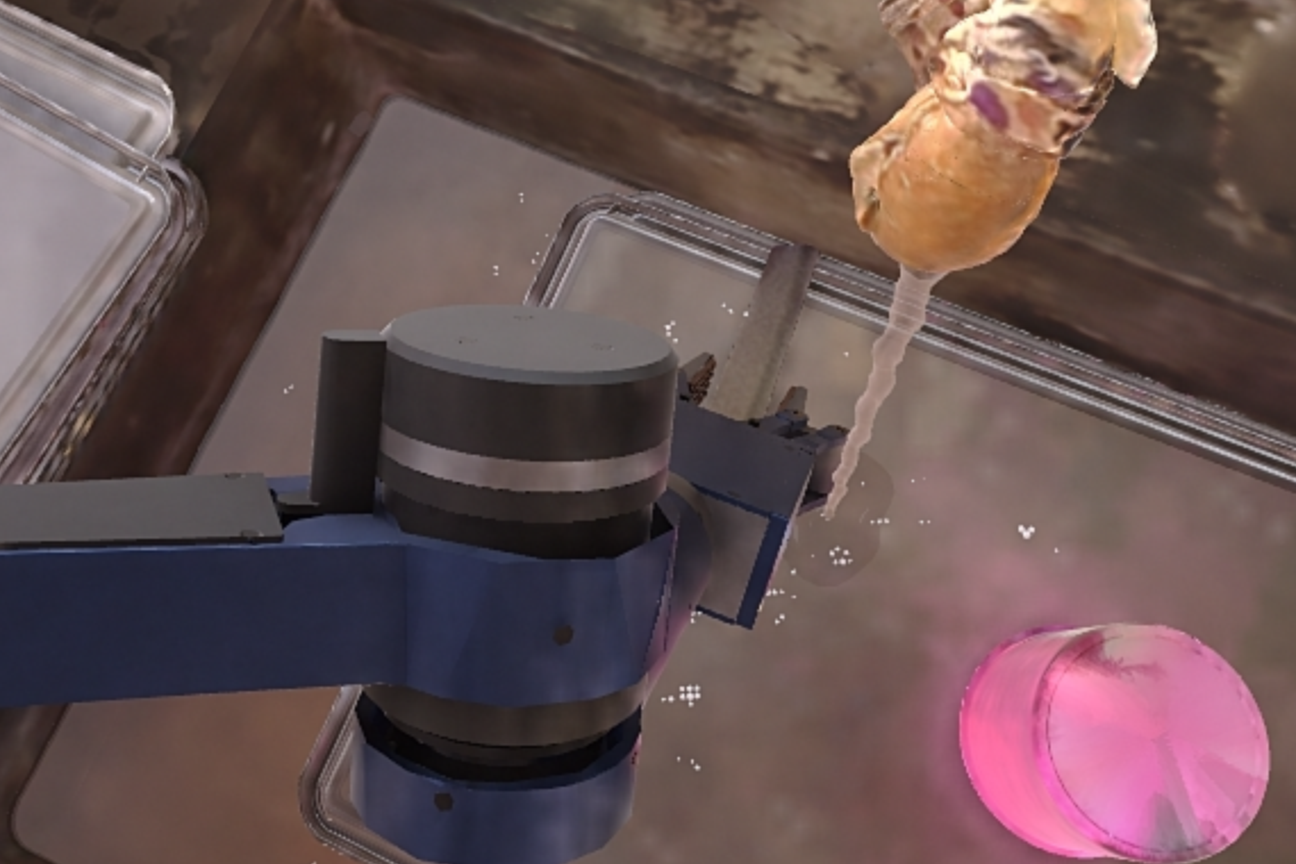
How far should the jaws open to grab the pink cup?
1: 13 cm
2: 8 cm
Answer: 2
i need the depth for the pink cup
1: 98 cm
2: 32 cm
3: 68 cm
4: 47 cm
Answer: 4
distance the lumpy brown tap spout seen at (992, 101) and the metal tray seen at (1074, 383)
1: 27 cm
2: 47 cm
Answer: 2
